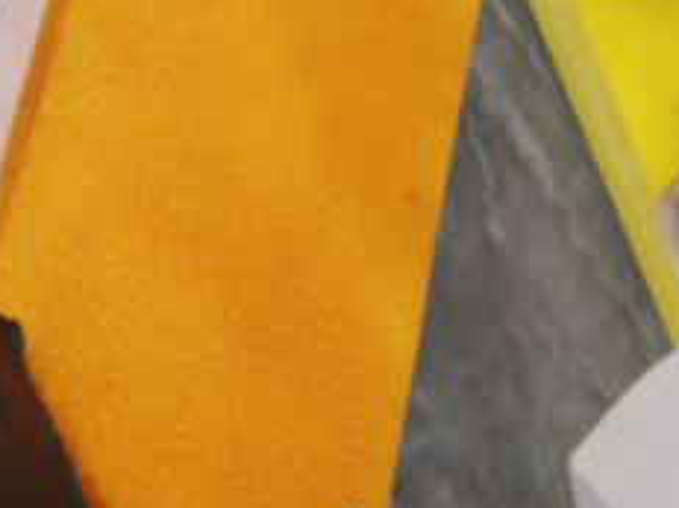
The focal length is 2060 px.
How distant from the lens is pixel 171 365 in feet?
0.860

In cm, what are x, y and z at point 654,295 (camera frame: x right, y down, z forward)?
(6.3, 0.8, 41.6)

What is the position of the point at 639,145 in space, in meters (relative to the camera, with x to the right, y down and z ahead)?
(0.057, -0.021, 0.399)

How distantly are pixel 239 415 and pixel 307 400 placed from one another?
0.041ft

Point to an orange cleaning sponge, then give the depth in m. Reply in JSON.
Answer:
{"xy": [224, 406], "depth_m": 0.267}

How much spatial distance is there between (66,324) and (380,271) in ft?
0.187

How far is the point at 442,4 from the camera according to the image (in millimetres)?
317

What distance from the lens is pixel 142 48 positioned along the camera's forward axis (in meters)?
0.271

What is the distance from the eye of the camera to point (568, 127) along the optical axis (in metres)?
0.405

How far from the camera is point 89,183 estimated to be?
0.259 metres

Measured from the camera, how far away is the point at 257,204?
27.9 cm

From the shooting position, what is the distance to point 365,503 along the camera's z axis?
0.280 metres

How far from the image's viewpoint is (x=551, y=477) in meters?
0.399

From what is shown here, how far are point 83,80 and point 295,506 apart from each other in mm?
62
